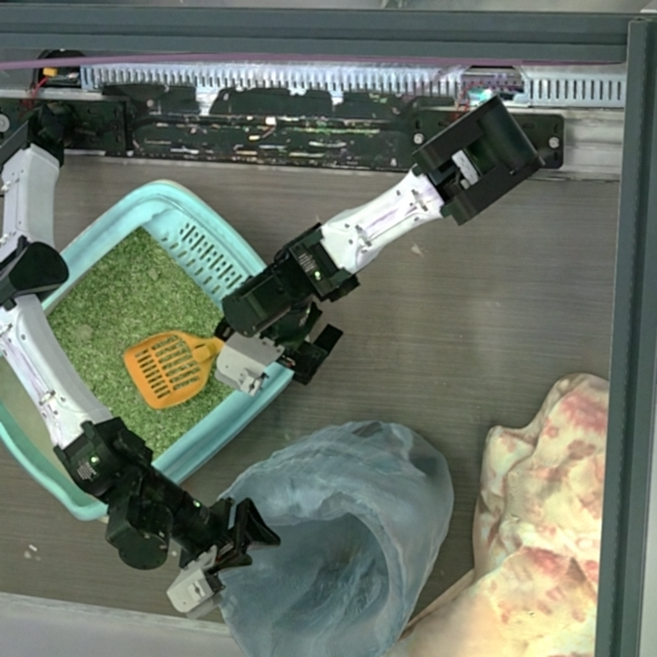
Prompt: Please tell me the depth of the yellow-orange litter scoop at column 150, row 396 as seen from the camera. I need it in m.
Response: 2.34

Prompt: Could you tell me how far apart the point at column 446, row 612 and the yellow-orange litter scoop at column 150, row 396 really are? I need it in m.
Response: 0.52

Prompt: Camera distance of the point at column 446, row 612? I need it in m.
Response: 2.24

